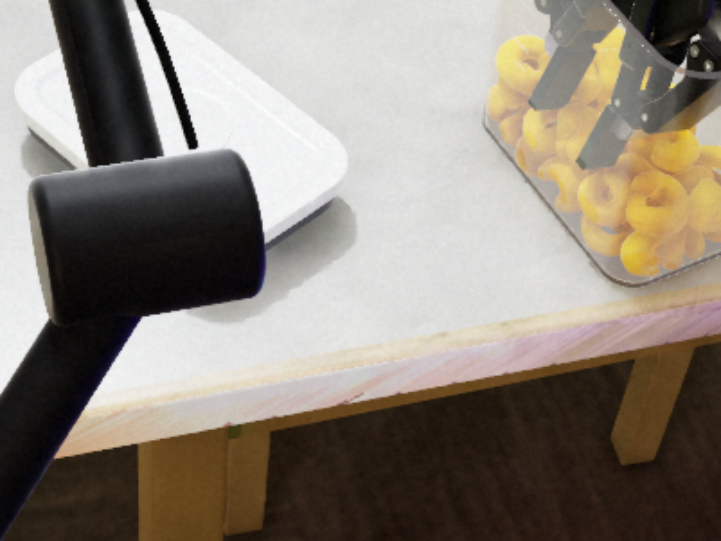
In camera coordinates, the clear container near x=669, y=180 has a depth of 83 cm.
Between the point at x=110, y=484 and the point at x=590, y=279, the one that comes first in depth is the point at x=590, y=279.
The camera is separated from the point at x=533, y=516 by 170 cm.
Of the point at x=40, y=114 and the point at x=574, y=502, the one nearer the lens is the point at x=40, y=114.
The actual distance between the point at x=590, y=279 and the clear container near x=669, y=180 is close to 9 cm.
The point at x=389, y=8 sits 102 cm from the camera.
